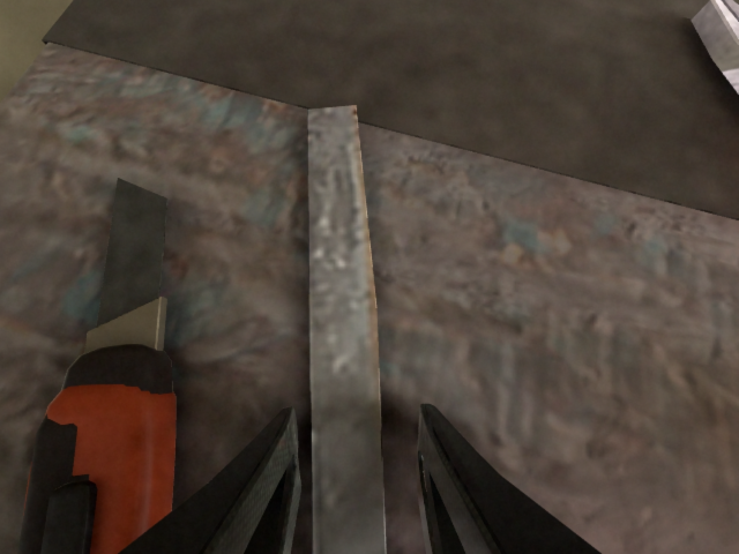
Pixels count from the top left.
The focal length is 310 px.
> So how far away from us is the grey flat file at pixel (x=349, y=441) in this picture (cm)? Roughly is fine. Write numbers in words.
Nine centimetres.
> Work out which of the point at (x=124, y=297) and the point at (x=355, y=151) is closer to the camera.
The point at (x=124, y=297).
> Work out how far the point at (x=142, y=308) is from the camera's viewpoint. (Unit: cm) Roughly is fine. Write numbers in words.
Ten centimetres.
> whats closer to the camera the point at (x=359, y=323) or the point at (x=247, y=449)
The point at (x=247, y=449).
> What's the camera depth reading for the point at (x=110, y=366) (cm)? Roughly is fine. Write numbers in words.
Nine centimetres.
